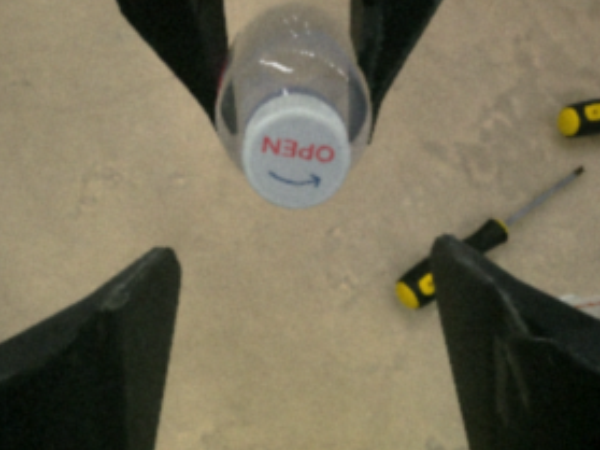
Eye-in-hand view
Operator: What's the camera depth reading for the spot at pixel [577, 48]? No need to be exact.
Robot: Around 49 centimeters.
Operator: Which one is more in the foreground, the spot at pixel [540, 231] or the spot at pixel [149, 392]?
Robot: The spot at pixel [149, 392].
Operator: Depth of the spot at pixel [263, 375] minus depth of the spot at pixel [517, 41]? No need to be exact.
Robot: Around -8 centimeters.
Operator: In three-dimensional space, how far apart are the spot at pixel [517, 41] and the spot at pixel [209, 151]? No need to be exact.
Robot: Around 29 centimeters.
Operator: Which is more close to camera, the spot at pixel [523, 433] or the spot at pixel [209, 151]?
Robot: The spot at pixel [523, 433].
